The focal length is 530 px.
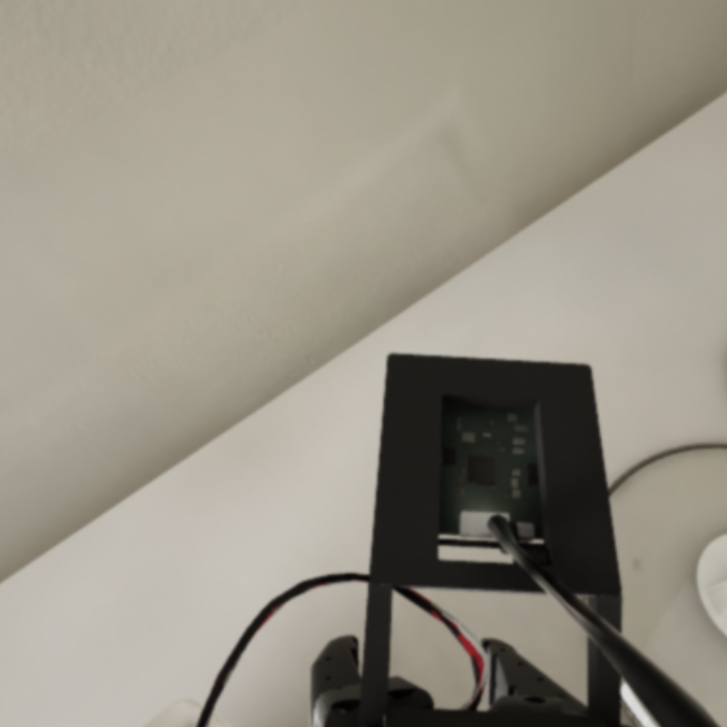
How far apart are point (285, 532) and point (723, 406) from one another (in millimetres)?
338

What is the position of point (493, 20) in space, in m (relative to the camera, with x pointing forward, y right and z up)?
(0.414, 0.110, 0.289)

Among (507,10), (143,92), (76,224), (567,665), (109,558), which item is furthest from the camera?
(109,558)

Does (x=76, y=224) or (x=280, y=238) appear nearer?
(x=76, y=224)

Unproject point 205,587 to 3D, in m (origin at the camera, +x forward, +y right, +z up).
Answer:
(0.431, -0.112, -0.162)

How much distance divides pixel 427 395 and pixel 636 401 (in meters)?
0.333

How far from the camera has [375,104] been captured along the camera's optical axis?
1.369 feet

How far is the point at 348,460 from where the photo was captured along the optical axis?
0.448 metres

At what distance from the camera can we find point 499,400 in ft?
0.387

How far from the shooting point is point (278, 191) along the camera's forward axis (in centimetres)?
43.1

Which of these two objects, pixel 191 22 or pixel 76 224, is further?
pixel 76 224

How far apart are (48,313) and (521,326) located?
1.212 ft

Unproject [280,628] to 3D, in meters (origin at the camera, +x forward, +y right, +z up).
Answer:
(0.395, -0.052, -0.177)

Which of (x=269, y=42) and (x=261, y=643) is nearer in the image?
(x=269, y=42)

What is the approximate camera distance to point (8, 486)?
0.499 meters

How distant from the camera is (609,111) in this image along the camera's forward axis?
0.538 metres

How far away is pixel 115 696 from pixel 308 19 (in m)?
0.483

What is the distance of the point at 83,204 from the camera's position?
1.231 ft

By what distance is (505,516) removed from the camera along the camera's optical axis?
110 mm

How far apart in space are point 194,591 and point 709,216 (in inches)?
21.25

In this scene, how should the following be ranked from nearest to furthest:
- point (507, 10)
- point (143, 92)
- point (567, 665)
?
point (567, 665) → point (143, 92) → point (507, 10)

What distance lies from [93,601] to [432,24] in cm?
52.1

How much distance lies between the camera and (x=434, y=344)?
484mm
